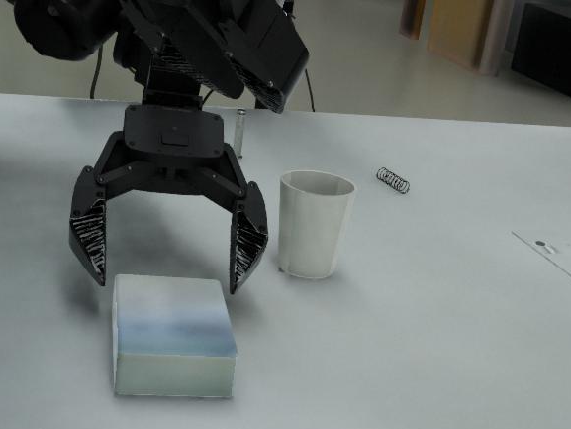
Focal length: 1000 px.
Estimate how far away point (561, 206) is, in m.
1.216
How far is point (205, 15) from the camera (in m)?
0.452
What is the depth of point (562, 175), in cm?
134.6
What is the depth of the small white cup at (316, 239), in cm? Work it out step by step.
Real size ≈ 10.0 cm
Endpoints: (315, 279), (319, 171)
Apparent size = sqrt((319 - 315)^2 + (279 - 171)^2) = 108 px
Depth = focal length * real size / apparent size = 1000 * 10.0 / 108 = 92.6 cm
